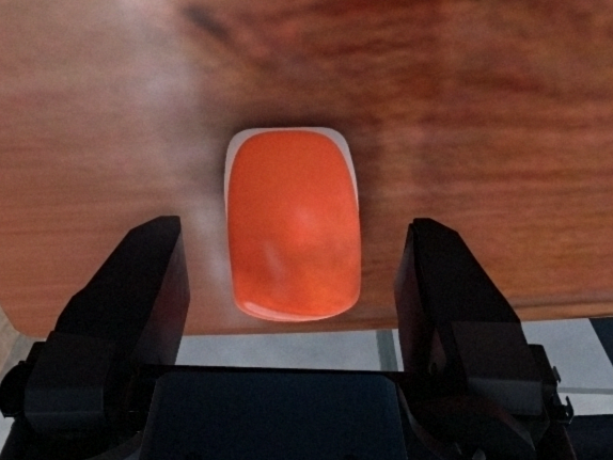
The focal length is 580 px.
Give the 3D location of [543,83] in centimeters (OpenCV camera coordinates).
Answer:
(5.7, -3.5, 13.9)

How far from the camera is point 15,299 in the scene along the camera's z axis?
18.5cm

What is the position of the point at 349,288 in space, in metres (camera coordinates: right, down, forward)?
(0.010, 0.014, 0.139)

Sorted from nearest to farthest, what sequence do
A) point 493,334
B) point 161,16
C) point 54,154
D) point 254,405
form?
point 254,405 → point 493,334 → point 161,16 → point 54,154

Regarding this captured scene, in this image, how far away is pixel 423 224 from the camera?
5.36 inches

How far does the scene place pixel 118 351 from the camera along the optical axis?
103 millimetres

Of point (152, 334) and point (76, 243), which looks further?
point (76, 243)

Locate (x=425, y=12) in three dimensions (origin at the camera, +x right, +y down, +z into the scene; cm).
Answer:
(2.6, -4.8, 12.8)

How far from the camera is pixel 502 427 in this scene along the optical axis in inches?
3.52

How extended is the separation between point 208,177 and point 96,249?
0.044 meters

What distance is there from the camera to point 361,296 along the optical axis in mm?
185

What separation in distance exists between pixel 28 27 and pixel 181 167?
48mm

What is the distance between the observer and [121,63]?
0.443 ft

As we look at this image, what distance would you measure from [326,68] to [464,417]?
85mm

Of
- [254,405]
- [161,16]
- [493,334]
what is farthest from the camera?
[161,16]

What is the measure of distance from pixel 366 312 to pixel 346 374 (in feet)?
0.403

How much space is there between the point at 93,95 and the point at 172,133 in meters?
0.021

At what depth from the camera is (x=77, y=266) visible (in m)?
0.176

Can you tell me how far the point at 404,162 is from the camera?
6.03 inches

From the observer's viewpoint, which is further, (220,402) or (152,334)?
(152,334)

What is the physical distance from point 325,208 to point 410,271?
0.078 ft

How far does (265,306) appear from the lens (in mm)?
140

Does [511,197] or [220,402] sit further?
[511,197]
